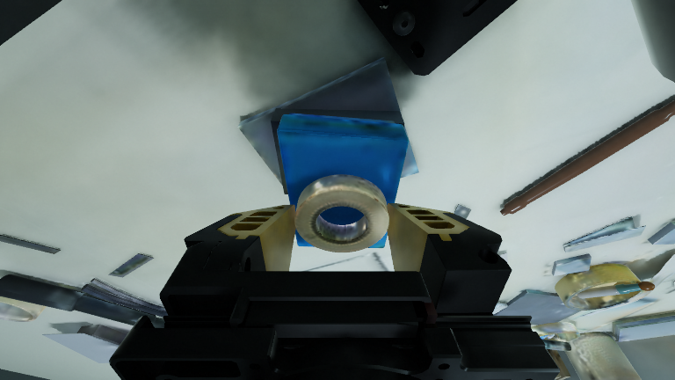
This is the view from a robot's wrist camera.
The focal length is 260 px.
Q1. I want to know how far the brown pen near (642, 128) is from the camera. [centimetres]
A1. 19.4 cm.

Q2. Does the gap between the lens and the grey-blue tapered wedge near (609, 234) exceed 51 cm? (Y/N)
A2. N.

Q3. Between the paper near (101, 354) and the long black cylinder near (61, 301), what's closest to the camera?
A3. The long black cylinder.

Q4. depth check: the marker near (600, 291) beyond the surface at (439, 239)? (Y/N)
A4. Y.

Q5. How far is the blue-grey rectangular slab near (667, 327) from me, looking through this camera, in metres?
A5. 0.439 m.

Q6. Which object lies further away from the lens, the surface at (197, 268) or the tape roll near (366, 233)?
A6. The tape roll near (366, 233).

